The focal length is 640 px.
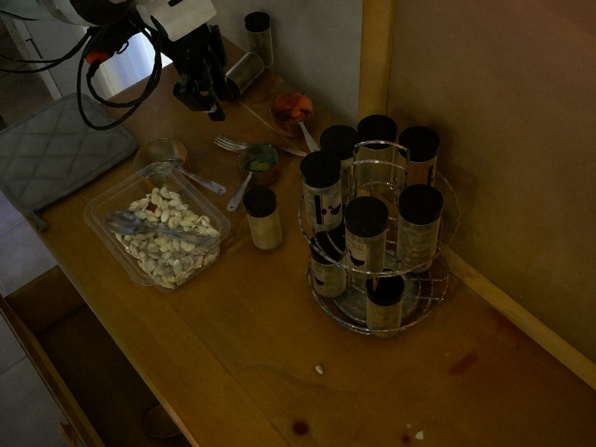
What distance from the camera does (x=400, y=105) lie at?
763 millimetres

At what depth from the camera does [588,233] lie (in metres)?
0.629

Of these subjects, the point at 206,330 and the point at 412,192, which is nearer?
the point at 412,192

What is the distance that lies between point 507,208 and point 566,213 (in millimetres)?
76

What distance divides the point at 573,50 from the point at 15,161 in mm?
861

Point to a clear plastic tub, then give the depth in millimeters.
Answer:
(174,178), 926 millimeters

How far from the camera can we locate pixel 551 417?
0.733 meters

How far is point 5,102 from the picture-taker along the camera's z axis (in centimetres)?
253.4

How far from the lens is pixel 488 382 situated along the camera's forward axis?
2.508 ft

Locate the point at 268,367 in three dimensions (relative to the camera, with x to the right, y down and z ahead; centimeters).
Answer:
(-3.6, 17.9, 80.0)

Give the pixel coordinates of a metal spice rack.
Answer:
[357,306]

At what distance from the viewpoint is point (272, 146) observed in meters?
1.015

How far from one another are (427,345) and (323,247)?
7.15 inches

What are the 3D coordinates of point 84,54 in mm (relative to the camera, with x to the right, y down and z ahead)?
(-264, -209, 795)

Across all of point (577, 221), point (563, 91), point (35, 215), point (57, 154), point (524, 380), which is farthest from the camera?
point (57, 154)

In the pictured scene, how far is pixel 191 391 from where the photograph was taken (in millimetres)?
790

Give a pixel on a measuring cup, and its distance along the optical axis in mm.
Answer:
(253,150), 1004 mm

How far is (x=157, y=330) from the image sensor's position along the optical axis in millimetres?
846

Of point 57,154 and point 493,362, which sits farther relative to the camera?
point 57,154

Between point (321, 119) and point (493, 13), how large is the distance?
49.9cm
